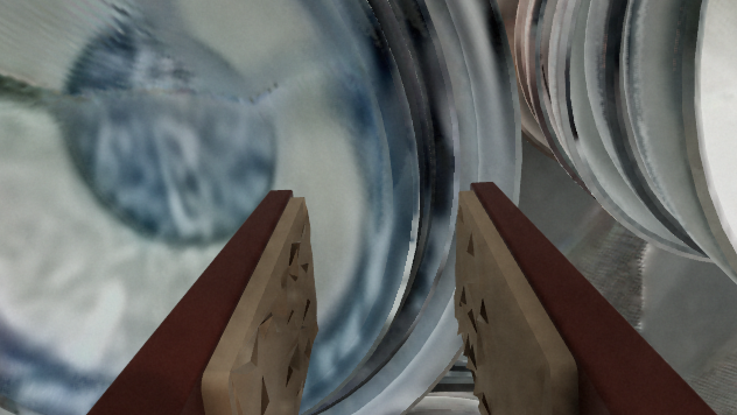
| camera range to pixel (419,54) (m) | 0.104 |
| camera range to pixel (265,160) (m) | 0.152 |
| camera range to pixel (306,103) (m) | 0.128 |
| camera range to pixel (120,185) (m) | 0.164 |
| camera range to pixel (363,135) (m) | 0.113 |
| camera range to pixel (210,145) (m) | 0.154 |
